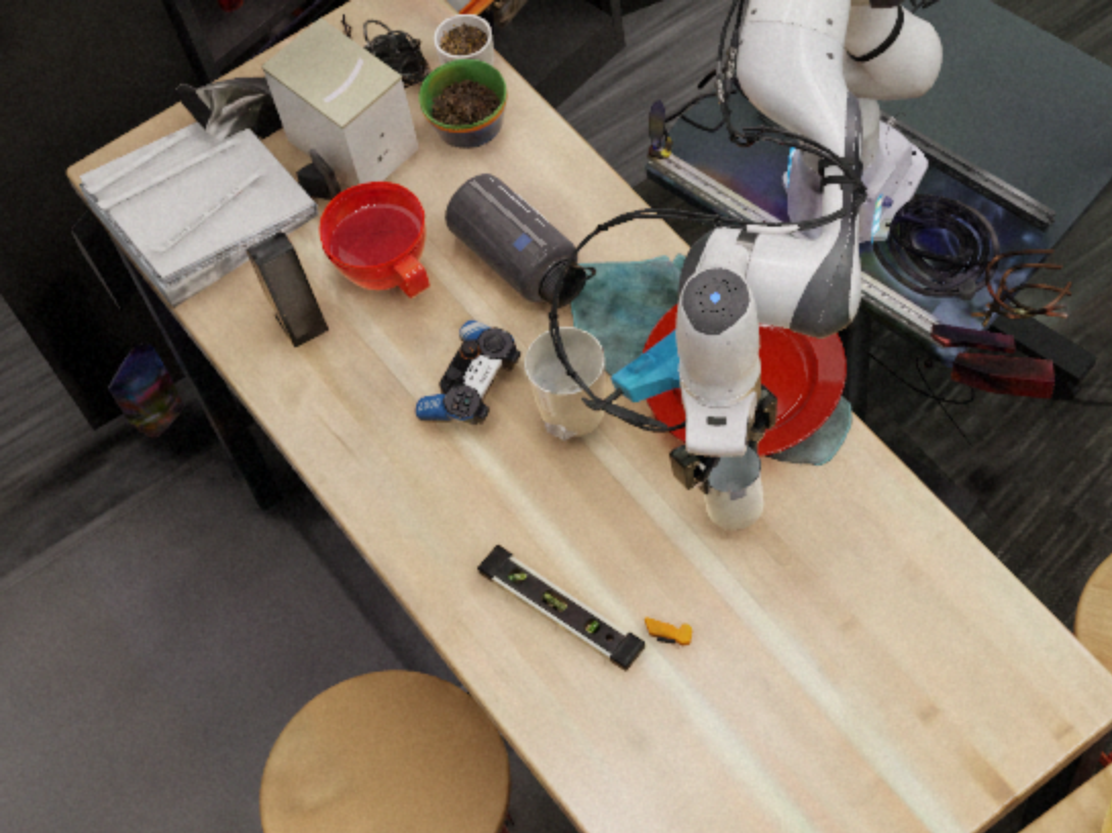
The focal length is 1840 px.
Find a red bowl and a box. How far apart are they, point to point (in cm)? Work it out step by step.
Red bowl: at (364, 231), depth ≈ 244.1 cm
Box: at (368, 94), depth ≈ 240.8 cm
Gap in the image plane ≈ 17.4 cm
Depth gap = 244.1 - 240.8 = 3.3 cm
Distance = √(gap in the image plane² + depth gap²) = √(17.4² + 3.3²) = 17.7 cm
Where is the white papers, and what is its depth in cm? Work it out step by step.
Location: (131, 219)
Opposite edges: (120, 233), (273, 156)
Apparent size = √((273 - 120)² + (233 - 156)²) = 171 px
Physical size ≈ 23.6 cm
Depth = focal length · physical size / apparent size = 1840 · 23.6 / 171 = 253.9 cm
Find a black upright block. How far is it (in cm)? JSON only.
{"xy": [276, 278], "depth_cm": 230.4}
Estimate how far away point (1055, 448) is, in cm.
337.4
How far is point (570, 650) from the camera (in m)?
2.178
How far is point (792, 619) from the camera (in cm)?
217.9
